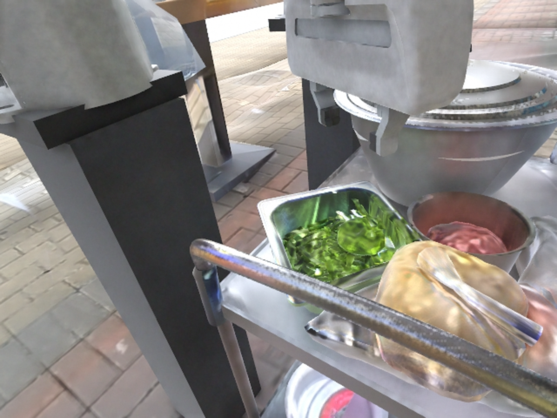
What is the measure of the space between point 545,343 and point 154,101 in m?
0.43

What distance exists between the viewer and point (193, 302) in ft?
1.65

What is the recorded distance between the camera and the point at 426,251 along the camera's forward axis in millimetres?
269

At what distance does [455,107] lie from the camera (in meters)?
0.36

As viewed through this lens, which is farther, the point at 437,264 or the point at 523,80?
the point at 523,80

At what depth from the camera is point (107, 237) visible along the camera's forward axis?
0.39 metres

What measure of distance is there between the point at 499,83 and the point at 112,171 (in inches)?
17.22

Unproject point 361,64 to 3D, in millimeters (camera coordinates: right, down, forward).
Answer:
(60, -105, 243)

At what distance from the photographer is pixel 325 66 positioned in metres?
0.29

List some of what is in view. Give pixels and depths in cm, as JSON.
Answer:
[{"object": "metal cart", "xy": [454, 351], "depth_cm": 18.9}]

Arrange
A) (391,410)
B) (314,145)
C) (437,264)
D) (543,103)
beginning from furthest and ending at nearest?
(314,145)
(543,103)
(391,410)
(437,264)

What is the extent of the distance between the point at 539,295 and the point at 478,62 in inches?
12.86

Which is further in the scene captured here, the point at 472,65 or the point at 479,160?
the point at 472,65

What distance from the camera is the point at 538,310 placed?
10.87 inches

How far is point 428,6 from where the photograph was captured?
0.18 meters

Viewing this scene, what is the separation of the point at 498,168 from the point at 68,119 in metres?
0.46

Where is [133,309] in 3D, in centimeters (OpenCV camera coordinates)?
(-21.4, 14.8, 49.4)

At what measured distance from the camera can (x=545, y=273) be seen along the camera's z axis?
0.29 meters
